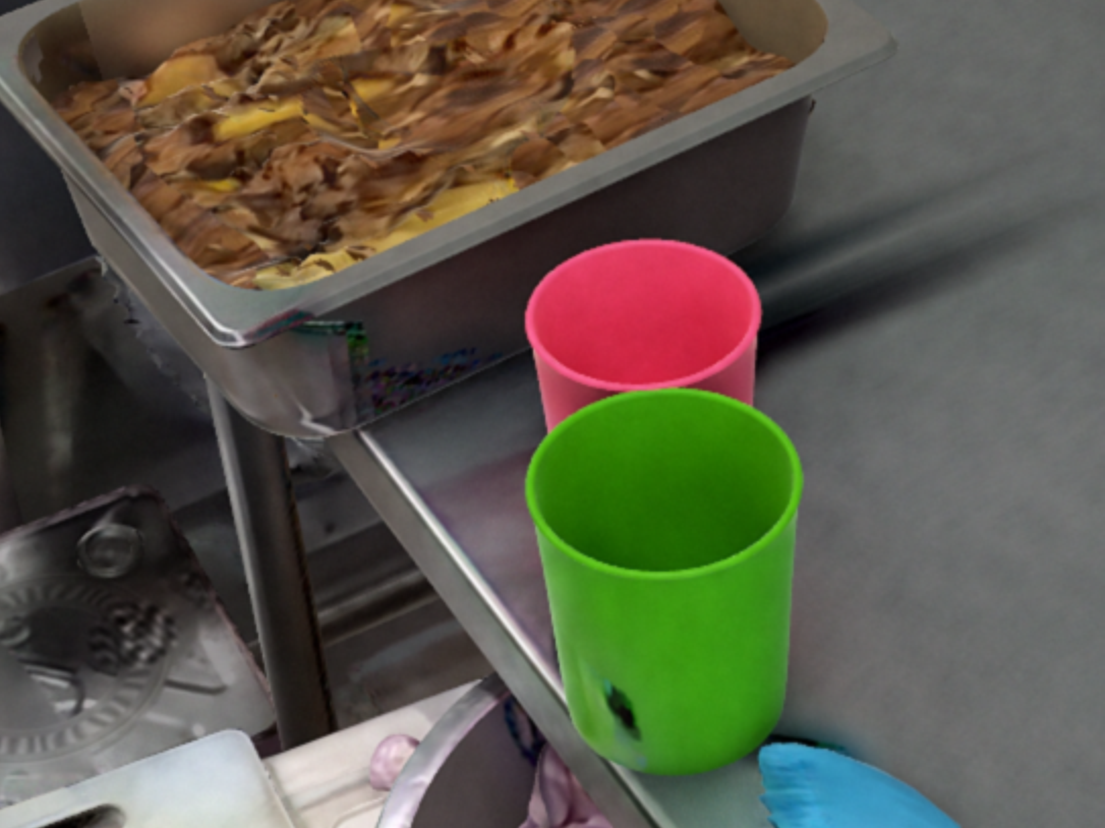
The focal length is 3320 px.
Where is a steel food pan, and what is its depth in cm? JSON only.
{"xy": [418, 340], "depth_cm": 135.4}
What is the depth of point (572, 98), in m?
1.43
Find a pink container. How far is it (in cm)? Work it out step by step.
Position in the image: (589, 355)
Edges: (531, 344), (760, 314)
Size in the image = √((760 − 531)² + (344 − 314)²) = 231 px
Real size ≈ 8.7 cm
Depth = focal length × real size ÷ size in the image = 3320 × 8.7 ÷ 231 = 125.0 cm
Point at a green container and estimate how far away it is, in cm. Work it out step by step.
Position in the image: (696, 694)
Edges: (664, 389), (664, 775)
Size in the image = 775 − 389 = 386 px
Real size ≈ 14.2 cm
Depth = focal length × real size ÷ size in the image = 3320 × 14.2 ÷ 386 = 122.1 cm
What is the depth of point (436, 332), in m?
1.36
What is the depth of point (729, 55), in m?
1.45
